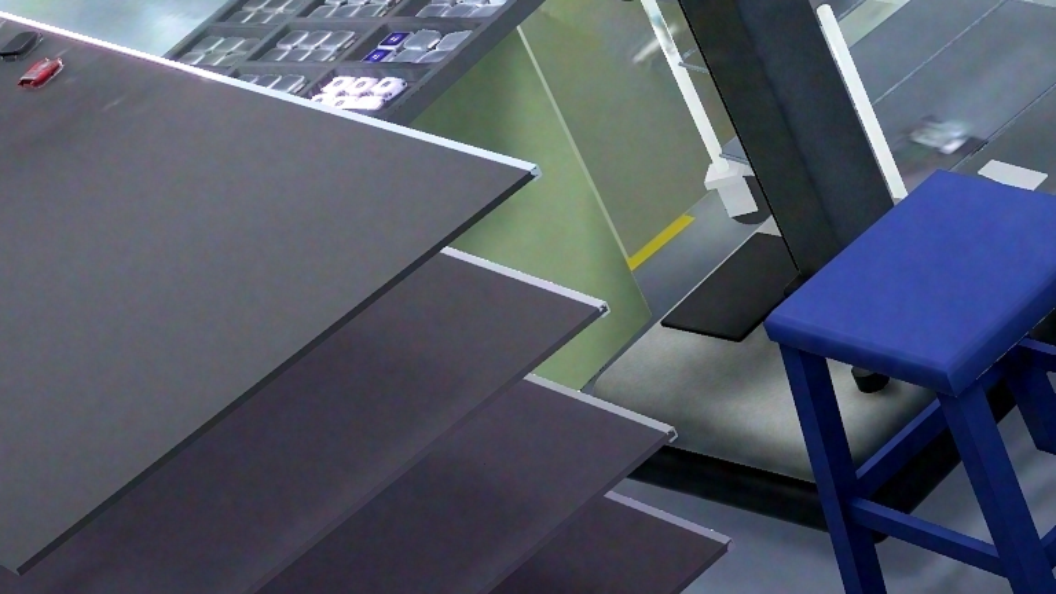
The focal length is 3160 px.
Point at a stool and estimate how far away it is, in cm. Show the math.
Location: (898, 288)
Opposite edges: (909, 194), (909, 543)
Size in the image = 543 − 194 = 349 px
Real size ≈ 39.3 cm
Depth = focal length × real size ÷ size in the image = 3160 × 39.3 ÷ 349 = 355.8 cm
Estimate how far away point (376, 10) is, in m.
4.11
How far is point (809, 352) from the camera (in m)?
3.50
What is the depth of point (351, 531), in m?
3.08
